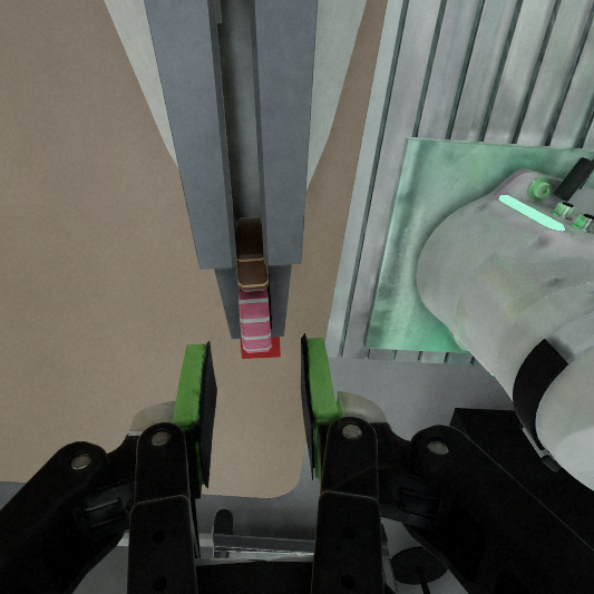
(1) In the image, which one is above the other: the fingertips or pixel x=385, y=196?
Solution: pixel x=385, y=196
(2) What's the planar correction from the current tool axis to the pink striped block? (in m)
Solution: 0.001 right / 0.005 up
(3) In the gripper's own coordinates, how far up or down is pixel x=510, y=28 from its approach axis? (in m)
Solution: 0.104 up
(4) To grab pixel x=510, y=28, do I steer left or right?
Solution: right
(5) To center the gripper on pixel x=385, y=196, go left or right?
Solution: right
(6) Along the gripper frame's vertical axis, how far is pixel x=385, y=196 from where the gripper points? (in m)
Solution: 0.039 down
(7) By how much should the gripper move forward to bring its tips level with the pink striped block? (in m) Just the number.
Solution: 0.016
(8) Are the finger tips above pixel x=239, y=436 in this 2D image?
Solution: yes
